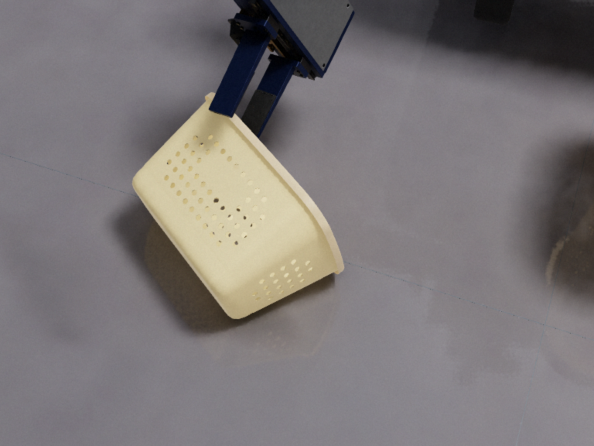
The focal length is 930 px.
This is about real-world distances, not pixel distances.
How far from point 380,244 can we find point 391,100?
0.223m

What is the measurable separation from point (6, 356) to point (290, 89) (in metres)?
0.469

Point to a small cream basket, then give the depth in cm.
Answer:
(179, 200), 91.4 cm

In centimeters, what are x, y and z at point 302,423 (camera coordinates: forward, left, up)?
(86.8, -0.5, -18.8)

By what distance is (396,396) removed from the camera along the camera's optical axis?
88.8 cm

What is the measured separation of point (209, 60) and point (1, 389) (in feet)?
1.628

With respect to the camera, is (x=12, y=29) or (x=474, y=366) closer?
(x=474, y=366)

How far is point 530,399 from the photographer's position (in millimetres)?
890

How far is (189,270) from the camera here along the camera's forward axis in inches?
38.27

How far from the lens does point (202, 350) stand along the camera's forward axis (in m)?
0.913

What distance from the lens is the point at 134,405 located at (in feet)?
2.870

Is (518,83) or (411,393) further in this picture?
(518,83)

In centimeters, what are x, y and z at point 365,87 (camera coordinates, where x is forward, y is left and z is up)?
(115.1, -8.5, 16.8)

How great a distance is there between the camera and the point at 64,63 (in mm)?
1161

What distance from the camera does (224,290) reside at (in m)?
0.870

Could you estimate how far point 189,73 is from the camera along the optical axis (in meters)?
1.157

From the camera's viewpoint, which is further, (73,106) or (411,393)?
(73,106)

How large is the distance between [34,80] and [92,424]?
0.477 meters
